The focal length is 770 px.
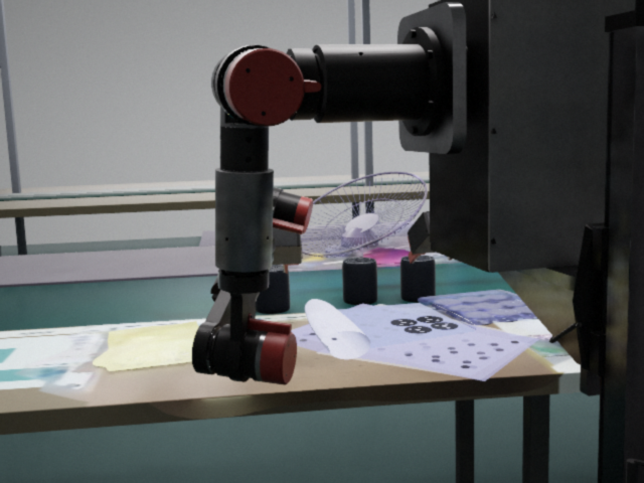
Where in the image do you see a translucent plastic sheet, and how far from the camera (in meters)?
[480, 359], 1.133 meters

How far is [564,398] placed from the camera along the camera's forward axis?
3003 mm

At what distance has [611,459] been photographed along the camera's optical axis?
29.76 inches

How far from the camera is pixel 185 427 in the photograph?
284.4 centimetres

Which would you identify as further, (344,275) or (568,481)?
(568,481)

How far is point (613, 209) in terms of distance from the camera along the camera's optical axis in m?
0.725

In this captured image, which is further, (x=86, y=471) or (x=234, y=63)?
(x=86, y=471)

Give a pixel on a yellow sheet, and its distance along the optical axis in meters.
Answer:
[130, 344], 1.269 meters

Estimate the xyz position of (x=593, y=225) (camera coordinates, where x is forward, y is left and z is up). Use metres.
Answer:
(0.757, -0.268, 0.015)

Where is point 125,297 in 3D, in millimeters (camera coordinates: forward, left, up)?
(1660, 426, -121)

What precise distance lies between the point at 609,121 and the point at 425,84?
190 mm

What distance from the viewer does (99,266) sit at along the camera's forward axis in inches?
79.07

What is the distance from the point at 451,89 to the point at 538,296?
0.868ft

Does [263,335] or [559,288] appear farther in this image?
[263,335]

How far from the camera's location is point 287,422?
2861 mm

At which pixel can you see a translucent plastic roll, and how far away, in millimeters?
(344, 345), 1222 millimeters

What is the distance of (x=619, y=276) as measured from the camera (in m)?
0.723

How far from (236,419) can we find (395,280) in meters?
1.388

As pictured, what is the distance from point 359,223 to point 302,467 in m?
0.882

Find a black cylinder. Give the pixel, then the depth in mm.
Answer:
[358,275], 1506 mm

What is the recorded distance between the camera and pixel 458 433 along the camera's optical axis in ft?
6.611
